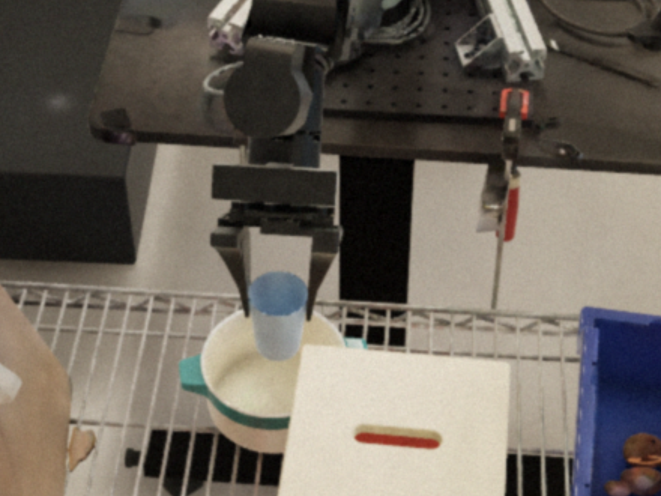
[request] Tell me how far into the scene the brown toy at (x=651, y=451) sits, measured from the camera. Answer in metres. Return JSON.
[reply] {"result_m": 1.26}
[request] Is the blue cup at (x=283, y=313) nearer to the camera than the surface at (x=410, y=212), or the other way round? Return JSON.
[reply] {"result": "blue cup at (x=283, y=313)"}
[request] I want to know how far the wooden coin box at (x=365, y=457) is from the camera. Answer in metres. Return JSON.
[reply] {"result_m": 1.02}
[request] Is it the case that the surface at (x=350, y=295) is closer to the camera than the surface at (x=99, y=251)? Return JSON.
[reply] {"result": true}
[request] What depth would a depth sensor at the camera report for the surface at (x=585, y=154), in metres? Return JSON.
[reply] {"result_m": 1.50}
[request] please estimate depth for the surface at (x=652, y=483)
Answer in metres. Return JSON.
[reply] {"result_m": 1.24}
